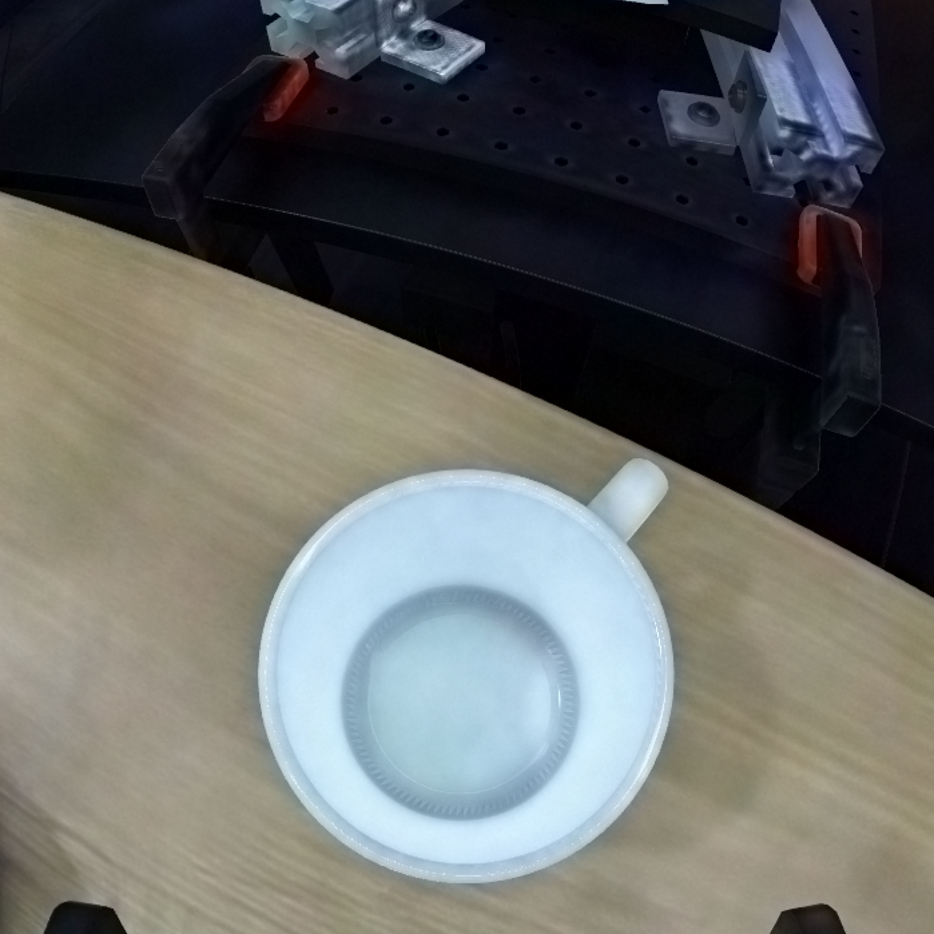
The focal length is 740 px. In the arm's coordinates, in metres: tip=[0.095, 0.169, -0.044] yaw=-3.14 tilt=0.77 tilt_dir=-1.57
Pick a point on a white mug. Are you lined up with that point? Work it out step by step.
White mug: at (476, 736)
Spot straight below the gripper: (444, 846)
Offset right in the image ~ 0.009 m
Offset up in the image ~ 0.025 m
Image right, in the arm's axes = (cos(yaw), sin(yaw)) = (cos(-3.14), sin(-3.14)) = (-1.000, -0.002)
Image up, in the arm's axes = (-sin(yaw), cos(yaw)) = (0.002, -1.000)
Move = offset right * image right + offset up * image up = 0.009 * (-1.000, -0.002) + 0.025 * (0.002, -1.000) = (-0.009, -0.025) m
New position = tip + move = (0.095, 0.169) + (-0.009, -0.025) = (0.086, 0.144) m
Length of the move = sqrt((-0.009)**2 + (-0.025)**2) = 0.027 m
Lined up (within 0.02 m)? 0.027 >= 0.02, so no
